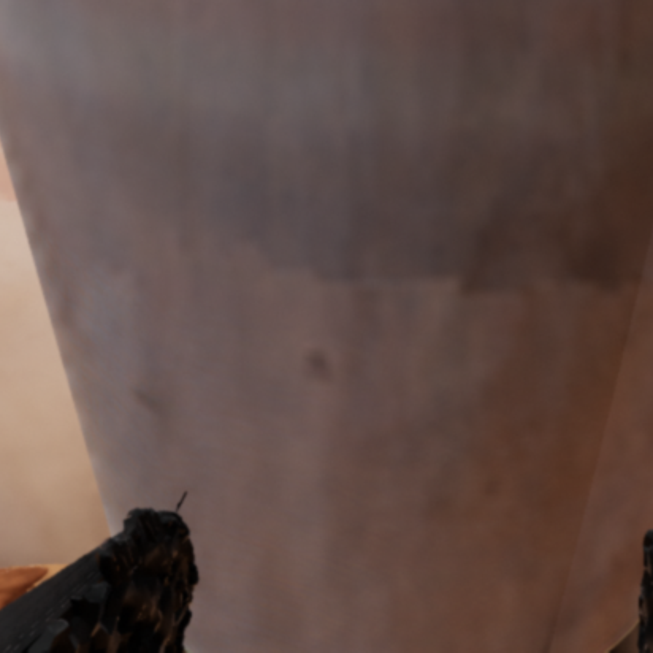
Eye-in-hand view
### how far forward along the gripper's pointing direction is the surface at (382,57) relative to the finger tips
15 mm.

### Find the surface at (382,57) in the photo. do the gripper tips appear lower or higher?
Lower.

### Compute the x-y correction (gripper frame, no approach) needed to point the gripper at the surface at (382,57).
4 mm to the left and 60 mm up.

